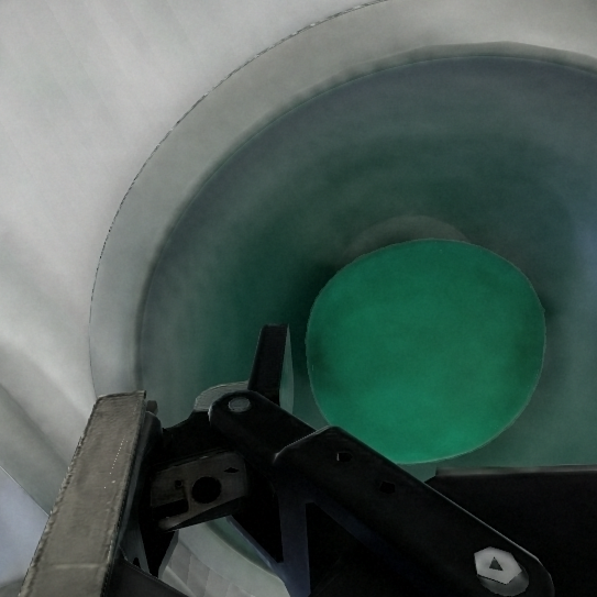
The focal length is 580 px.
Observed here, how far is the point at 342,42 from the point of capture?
0.11m

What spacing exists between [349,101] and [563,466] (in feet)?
0.29

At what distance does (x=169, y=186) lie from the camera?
117 mm

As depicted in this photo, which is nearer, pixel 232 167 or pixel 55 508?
pixel 55 508

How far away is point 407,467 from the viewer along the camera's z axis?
19.4cm

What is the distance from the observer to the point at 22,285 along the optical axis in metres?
0.13

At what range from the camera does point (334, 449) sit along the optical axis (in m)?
0.09

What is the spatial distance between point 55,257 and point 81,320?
0.61 inches

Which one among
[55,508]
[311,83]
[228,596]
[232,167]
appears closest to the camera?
[55,508]

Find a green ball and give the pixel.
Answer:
(397, 384)

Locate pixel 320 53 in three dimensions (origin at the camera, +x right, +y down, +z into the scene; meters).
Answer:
(0.004, -0.045, 0.107)

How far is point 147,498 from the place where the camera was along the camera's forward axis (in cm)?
10.8

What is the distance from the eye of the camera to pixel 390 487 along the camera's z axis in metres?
0.08

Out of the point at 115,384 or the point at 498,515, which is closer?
the point at 498,515

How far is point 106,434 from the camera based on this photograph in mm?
98

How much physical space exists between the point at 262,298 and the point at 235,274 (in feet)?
0.05

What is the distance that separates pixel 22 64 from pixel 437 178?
0.368 ft

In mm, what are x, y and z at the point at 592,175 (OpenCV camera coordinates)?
(76, -32, 151)
